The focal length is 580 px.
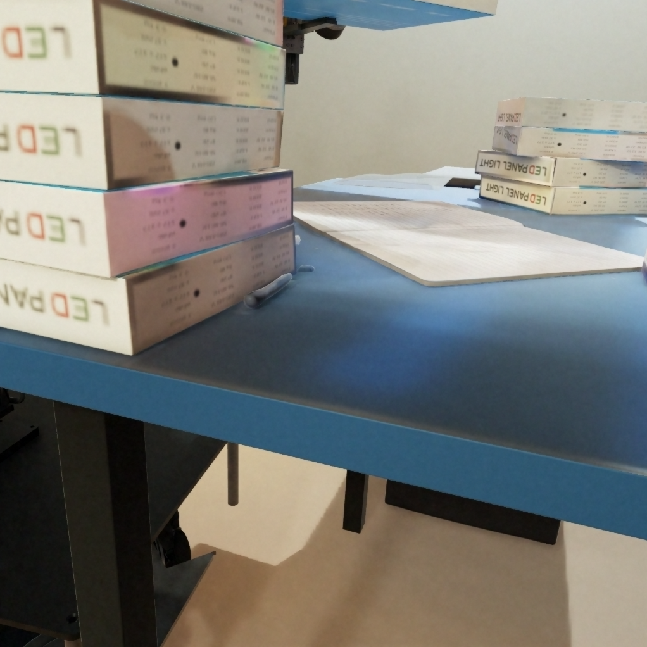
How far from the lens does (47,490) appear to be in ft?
2.656

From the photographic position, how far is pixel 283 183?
380 mm

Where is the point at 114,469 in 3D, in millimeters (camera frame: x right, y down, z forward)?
(-137, 96, 382)

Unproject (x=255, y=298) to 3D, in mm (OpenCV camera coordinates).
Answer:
(-39, -14, 336)

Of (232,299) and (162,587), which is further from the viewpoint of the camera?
(162,587)

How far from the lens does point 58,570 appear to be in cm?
67.2

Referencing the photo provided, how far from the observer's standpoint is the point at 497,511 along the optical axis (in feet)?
4.114

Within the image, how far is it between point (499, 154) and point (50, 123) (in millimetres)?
745

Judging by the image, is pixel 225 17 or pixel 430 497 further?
pixel 430 497

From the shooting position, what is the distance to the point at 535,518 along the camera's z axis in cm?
123.3

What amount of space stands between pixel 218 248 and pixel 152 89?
0.091m

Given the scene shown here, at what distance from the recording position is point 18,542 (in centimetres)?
71.1

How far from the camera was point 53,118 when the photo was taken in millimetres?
239

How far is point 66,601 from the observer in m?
0.631

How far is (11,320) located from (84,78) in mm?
127

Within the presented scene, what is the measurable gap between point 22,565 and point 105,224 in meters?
0.599

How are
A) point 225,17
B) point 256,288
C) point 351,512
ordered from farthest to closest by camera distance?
point 351,512 > point 256,288 > point 225,17

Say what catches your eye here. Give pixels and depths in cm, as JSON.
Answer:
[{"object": "open lined notebook", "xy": [490, 246], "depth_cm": 53.6}, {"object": "pen tube", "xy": [266, 290], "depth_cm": 35.1}, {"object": "box", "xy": [200, 138], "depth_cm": 29.9}, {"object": "translucent plastic sheet", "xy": [387, 179], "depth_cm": 93.6}]
